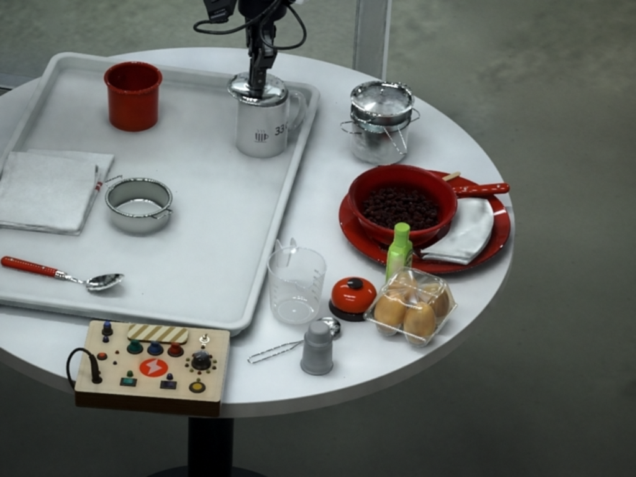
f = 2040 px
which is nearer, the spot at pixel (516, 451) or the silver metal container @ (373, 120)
Of the spot at pixel (516, 451) and the silver metal container @ (373, 120), the one in front from the camera's view is the silver metal container @ (373, 120).

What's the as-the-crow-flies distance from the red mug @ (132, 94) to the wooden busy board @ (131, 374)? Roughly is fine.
Going straight from the red mug @ (132, 94) to the wooden busy board @ (131, 374) covers 61 cm.

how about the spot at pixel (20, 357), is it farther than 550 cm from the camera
No

